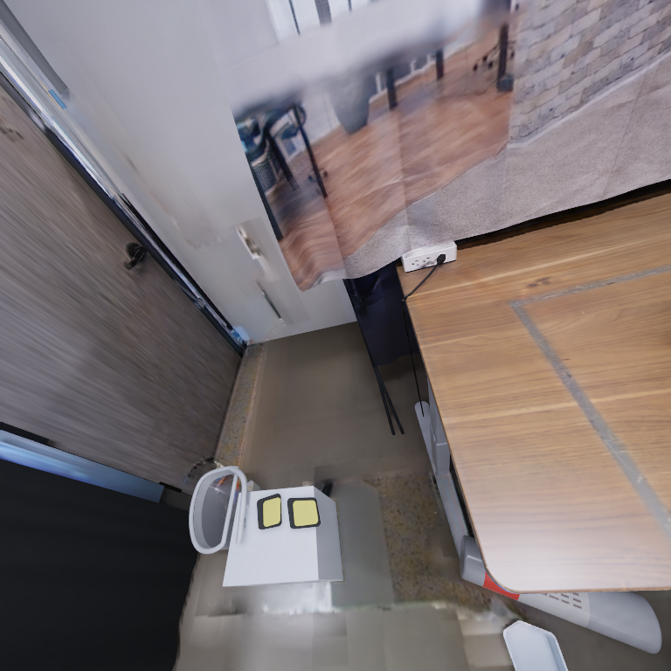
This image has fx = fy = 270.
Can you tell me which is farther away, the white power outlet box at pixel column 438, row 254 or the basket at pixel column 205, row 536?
The basket
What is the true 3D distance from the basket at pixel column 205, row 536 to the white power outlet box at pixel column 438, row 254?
About 130.5 cm
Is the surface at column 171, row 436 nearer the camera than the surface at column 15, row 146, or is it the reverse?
The surface at column 15, row 146
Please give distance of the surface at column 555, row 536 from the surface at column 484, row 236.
About 72.5 cm
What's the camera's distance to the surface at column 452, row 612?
About 91.5 cm
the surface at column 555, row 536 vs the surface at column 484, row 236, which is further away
The surface at column 484, row 236
